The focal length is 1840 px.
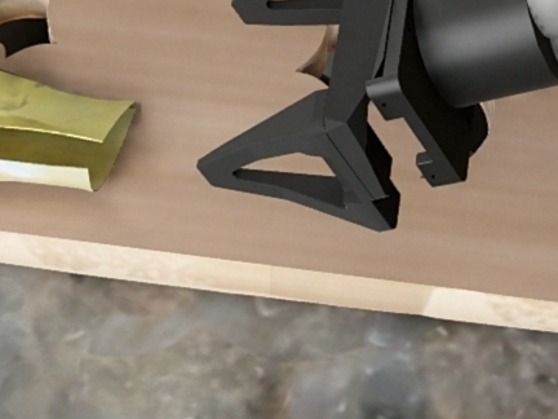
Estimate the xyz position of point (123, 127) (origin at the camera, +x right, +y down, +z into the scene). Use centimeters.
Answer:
(-7.1, -3.7, 83.7)

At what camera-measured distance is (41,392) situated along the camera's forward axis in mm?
779

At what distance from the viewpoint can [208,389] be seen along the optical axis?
77.9 cm

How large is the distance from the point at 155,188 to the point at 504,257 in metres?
0.16

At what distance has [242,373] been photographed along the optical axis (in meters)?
0.78

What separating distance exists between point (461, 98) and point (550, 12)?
0.05 m

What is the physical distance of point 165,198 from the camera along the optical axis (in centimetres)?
81.3

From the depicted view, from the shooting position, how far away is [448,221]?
0.81m

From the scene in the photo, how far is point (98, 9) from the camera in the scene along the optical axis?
0.89 m

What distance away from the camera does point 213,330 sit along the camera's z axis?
79.8cm

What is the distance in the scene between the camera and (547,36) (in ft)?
2.26

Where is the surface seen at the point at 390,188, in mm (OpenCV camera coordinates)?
(44, -8, 721)

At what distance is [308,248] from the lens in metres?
0.80

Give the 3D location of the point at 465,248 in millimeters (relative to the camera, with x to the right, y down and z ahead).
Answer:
(81, 17, 795)
